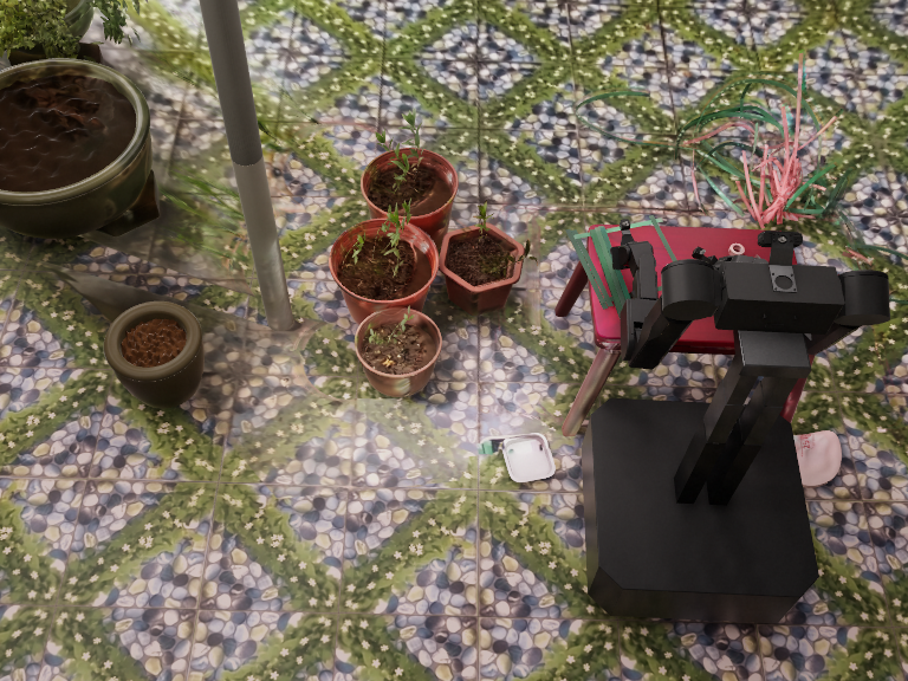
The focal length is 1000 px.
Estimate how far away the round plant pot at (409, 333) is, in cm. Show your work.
True span ≈ 27.9 cm
Edge pixels: (384, 313), (419, 390)
Span in the image = √((419 − 384)² + (390 − 313)²) = 85 px
Distance from the camera = focal length × true span ÷ span in the image = 1000 × 27.9 ÷ 85 = 328.2 cm
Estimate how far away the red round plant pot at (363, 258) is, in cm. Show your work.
True span ≈ 36.4 cm
Edge pixels: (340, 290), (435, 243)
Span in the image = √((435 − 340)² + (290 − 243)²) = 106 px
Distance from the camera = focal length × true span ÷ span in the image = 1000 × 36.4 ÷ 106 = 343.4 cm
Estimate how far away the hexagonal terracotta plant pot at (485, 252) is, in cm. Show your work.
True span ≈ 29.7 cm
Edge pixels: (449, 297), (507, 234)
Span in the image = √((507 − 449)² + (297 − 234)²) = 86 px
Distance from the camera = focal length × true span ÷ span in the image = 1000 × 29.7 ÷ 86 = 345.3 cm
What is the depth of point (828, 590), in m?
2.97
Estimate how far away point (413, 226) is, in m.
3.38
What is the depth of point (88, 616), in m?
2.85
